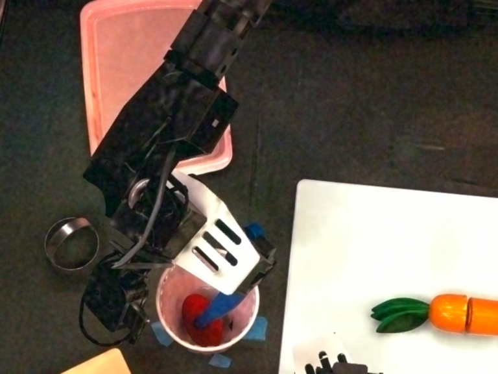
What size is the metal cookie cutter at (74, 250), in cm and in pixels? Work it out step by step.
Real span ~ 6.4 cm
Endpoints: (60, 220), (87, 275)
Span in pixels = sqrt((87 - 60)**2 + (275 - 220)**2) = 61 px
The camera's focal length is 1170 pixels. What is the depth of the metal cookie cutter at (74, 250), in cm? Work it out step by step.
Distance from the camera = focal length * real span / span in pixels = 1170 * 6.4 / 61 = 122.8 cm
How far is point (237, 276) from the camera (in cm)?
96.1
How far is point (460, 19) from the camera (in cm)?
128.1
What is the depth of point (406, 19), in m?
1.277
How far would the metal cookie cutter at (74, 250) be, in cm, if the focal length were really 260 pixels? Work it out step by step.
Distance from the camera = focal length * real span / span in pixels = 260 * 6.4 / 61 = 27.3 cm
